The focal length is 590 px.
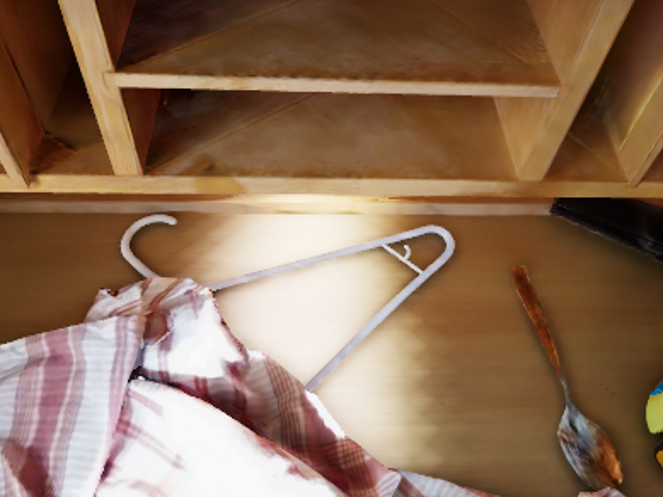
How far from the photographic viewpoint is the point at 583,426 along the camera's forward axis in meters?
0.471

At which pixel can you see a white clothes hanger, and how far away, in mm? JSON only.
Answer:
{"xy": [219, 286], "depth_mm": 526}

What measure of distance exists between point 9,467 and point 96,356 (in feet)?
0.303

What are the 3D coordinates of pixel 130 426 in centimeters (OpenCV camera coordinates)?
(-14.8, 13.1, 44.5)

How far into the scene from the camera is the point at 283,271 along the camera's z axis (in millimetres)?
542

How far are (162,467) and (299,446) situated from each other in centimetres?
9.9

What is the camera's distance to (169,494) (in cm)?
41.9

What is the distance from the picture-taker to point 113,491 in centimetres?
42.0

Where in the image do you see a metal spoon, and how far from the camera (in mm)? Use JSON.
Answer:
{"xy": [600, 463], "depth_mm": 451}

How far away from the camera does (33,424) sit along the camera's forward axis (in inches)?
17.73

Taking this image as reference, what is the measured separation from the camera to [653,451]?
45.6 centimetres

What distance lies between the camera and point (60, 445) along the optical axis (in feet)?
1.425

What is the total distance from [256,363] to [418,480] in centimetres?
15.1

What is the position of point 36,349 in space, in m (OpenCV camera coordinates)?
(-0.230, 0.079, 0.470)

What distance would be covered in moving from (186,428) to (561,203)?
0.397 metres

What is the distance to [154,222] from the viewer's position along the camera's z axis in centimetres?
57.0
